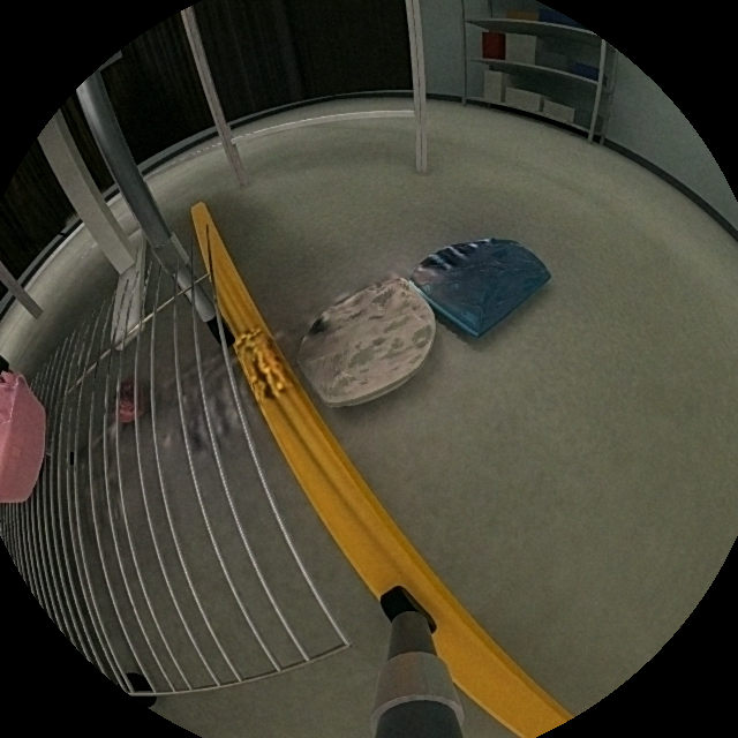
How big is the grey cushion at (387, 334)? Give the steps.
True size ~ 12.2 cm
Opposite edges: (306, 377), (432, 311)
Apparent size = sqrt((432 - 306)**2 + (377 - 311)**2) = 142 px
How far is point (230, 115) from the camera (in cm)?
44.9
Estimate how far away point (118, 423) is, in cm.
11.4
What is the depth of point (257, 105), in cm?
42.9
